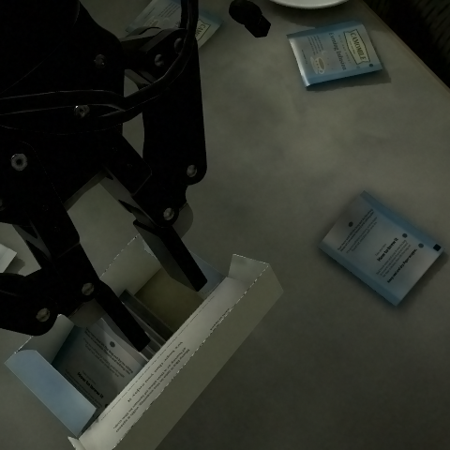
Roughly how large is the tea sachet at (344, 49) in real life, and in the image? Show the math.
Real size ~ 7.3 cm
Edge pixels: (296, 60), (371, 43)
Size in pixels = sqrt((371 - 296)**2 + (60 - 43)**2) = 77 px
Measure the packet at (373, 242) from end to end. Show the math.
Real size ~ 7.6 cm
Edge pixels: (340, 216), (419, 277)
Size in pixels = sqrt((419 - 340)**2 + (277 - 216)**2) = 100 px
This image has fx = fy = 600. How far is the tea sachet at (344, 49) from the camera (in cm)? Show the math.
Depth = focal length * real size / size in pixels = 600 * 7.3 / 77 = 56.9 cm
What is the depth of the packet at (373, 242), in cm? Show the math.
Depth = focal length * real size / size in pixels = 600 * 7.6 / 100 = 45.6 cm
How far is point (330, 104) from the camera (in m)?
0.546
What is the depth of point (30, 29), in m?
0.159
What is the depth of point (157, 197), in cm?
22.9
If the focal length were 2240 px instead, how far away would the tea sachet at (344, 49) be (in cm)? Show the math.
Depth = focal length * real size / size in pixels = 2240 * 7.3 / 77 = 212.4 cm
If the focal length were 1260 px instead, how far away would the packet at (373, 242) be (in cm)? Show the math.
Depth = focal length * real size / size in pixels = 1260 * 7.6 / 100 = 95.8 cm
